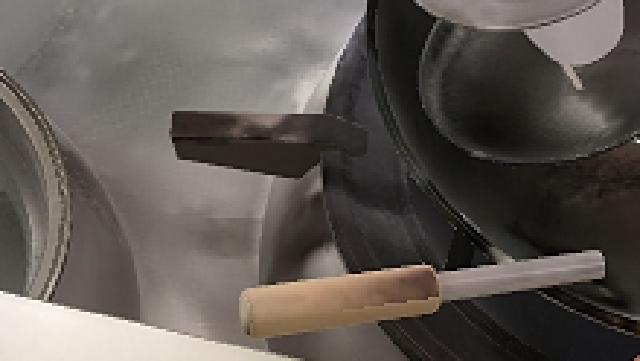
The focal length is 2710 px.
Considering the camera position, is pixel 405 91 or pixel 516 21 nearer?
pixel 516 21

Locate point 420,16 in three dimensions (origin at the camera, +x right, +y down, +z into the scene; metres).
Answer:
(0.066, -0.108, 1.793)

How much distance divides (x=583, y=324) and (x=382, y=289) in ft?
1.383

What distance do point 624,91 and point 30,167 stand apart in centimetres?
38.8

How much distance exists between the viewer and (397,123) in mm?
1699

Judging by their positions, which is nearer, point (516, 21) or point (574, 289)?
point (516, 21)

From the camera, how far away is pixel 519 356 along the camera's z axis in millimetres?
1687

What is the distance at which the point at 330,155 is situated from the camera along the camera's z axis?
177.0 centimetres

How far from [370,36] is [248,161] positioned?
0.136 m

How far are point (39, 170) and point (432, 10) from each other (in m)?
0.303

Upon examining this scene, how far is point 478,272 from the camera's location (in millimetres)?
1588

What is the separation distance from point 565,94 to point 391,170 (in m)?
0.127

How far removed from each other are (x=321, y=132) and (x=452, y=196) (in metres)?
0.104

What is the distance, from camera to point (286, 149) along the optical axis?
177.5 centimetres

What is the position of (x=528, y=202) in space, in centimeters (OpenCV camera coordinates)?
(13.6, 1.4, 177.4)

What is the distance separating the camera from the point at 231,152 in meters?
1.780

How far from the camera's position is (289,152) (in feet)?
5.832

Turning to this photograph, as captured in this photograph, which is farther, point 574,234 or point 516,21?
point 574,234

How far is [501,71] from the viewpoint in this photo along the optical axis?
1757 mm

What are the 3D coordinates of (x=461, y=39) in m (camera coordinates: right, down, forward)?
(0.092, -0.092, 1.770)

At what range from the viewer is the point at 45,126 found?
68.65 inches
